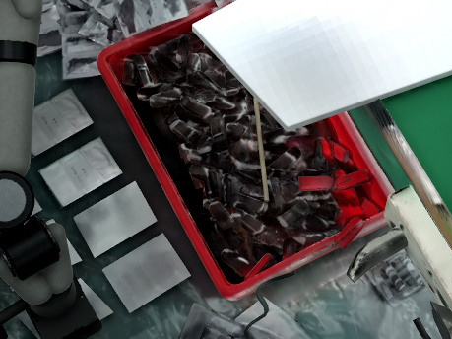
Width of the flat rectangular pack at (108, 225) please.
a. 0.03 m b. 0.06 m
b.

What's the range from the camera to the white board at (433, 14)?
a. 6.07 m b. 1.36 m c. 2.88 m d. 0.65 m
b.

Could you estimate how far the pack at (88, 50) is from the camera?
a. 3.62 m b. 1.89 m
b.

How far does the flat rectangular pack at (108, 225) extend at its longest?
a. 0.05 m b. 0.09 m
b.

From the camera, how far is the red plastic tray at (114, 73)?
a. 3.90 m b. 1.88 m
b.

